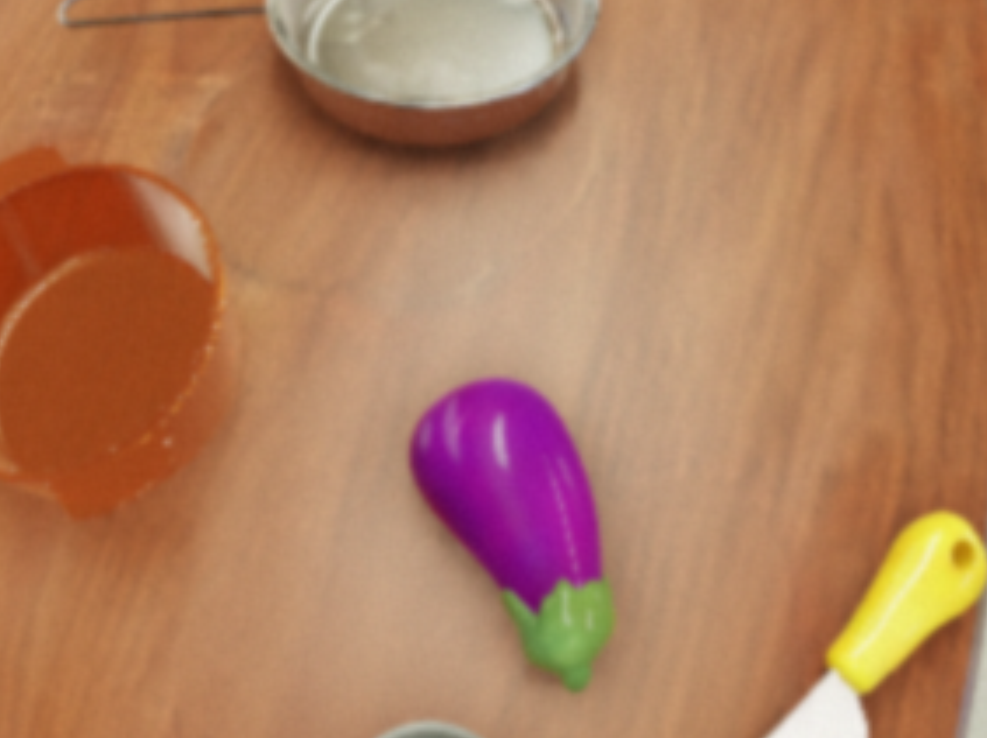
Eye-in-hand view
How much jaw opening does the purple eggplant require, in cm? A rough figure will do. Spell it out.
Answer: Three centimetres
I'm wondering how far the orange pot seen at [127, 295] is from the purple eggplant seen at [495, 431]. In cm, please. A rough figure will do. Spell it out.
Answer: Eleven centimetres
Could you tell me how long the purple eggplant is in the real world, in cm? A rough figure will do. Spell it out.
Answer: Seven centimetres
